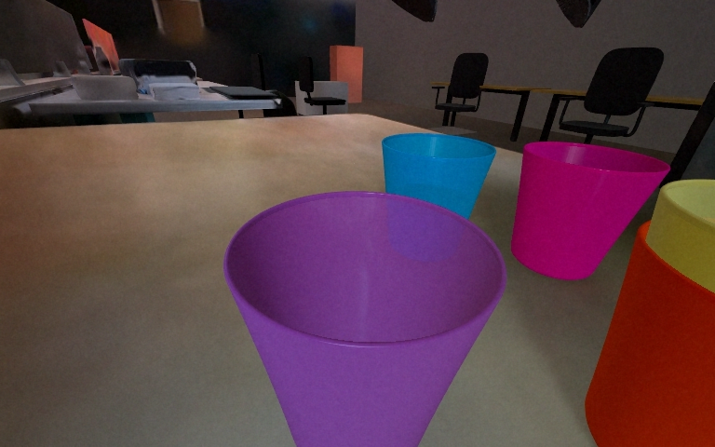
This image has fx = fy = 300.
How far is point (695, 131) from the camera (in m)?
0.44
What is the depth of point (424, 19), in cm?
19.0
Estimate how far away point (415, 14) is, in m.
0.20
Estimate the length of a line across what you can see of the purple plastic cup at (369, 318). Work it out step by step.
Actual span ~ 5.2 cm
Edges: (243, 318), (488, 318)
Span in the image = 488 - 243 = 245 px
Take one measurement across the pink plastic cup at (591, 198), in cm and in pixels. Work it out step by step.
Actual span ~ 10.1 cm
Edges: (581, 279), (598, 146)
Span in the image = sqrt((598 - 581)**2 + (279 - 146)**2) = 134 px
